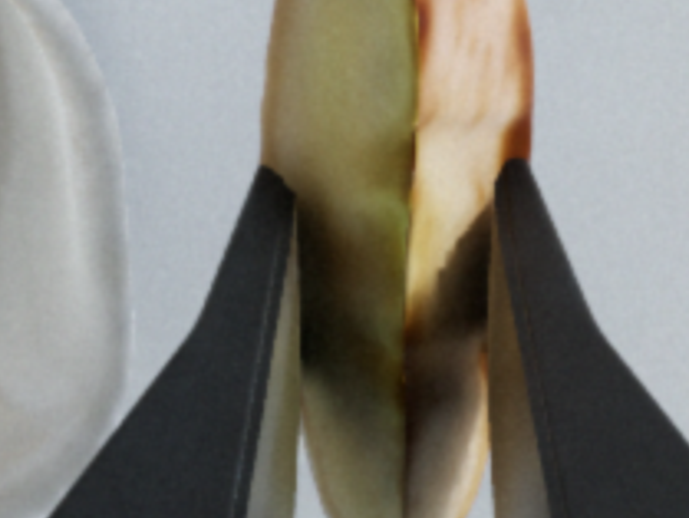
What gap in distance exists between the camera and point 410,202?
0.157 meters

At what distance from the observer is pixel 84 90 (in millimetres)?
189

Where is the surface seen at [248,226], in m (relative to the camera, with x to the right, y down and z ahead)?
(-0.008, -0.003, 0.168)

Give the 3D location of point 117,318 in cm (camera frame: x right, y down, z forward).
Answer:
(-2.5, 0.6, 20.8)

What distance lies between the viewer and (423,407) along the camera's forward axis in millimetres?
174

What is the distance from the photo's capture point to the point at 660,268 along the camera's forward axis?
0.900 feet

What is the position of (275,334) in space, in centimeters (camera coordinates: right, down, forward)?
(-0.6, 0.6, 15.7)

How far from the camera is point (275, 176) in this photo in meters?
0.174

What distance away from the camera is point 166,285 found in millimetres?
278

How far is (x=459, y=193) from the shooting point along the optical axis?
0.543 ft

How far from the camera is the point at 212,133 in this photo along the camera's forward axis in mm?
262

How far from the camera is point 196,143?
0.263m
